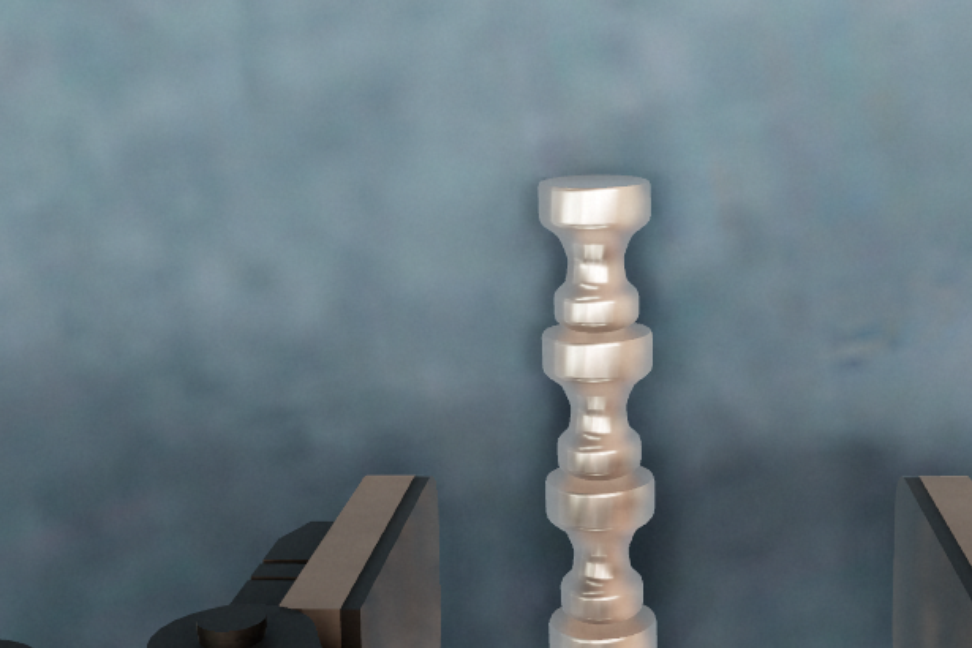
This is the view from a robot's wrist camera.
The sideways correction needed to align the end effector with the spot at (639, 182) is 0.3 centimetres left.
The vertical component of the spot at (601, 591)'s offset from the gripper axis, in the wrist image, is 0.5 centimetres down.
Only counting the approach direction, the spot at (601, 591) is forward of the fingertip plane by 1.0 centimetres.
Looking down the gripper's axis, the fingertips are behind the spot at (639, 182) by 1.2 centimetres.
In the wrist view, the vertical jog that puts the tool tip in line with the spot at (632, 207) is 3.7 centimetres up.
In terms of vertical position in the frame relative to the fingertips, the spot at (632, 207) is further up.
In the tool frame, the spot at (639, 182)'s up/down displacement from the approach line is 3.9 centimetres up.
